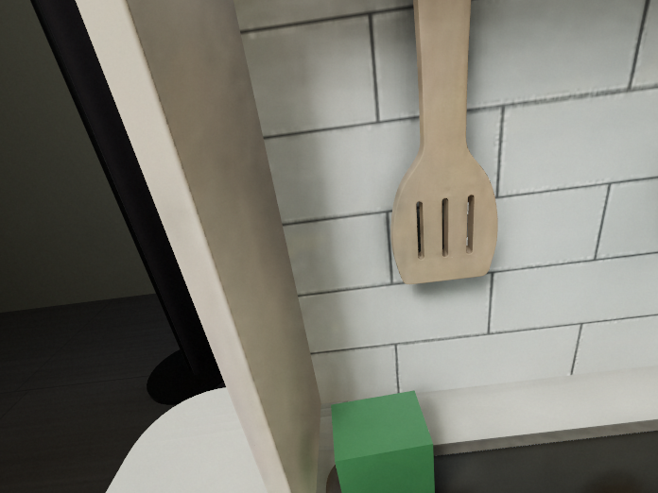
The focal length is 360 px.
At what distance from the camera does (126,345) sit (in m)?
1.30

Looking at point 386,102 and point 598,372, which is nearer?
point 386,102

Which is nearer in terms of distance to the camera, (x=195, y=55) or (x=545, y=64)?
(x=195, y=55)

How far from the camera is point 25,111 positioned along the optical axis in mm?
1365

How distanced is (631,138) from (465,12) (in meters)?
0.09

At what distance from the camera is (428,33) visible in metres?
0.11

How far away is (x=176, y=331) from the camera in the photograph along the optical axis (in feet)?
3.35

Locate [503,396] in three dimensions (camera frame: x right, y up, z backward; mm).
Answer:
(98, -84, -190)

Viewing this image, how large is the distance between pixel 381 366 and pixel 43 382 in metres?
1.41

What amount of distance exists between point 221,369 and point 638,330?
213 millimetres

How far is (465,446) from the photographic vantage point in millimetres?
164

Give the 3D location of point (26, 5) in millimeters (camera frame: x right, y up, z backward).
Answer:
(-940, 753, -1238)

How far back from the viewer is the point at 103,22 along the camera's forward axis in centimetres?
6.5

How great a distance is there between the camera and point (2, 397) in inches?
45.27

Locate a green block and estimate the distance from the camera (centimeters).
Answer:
(372,428), 13.9 centimeters

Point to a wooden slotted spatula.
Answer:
[438,51]

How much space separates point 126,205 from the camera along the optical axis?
878 mm

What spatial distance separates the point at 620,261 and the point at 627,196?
0.03 m
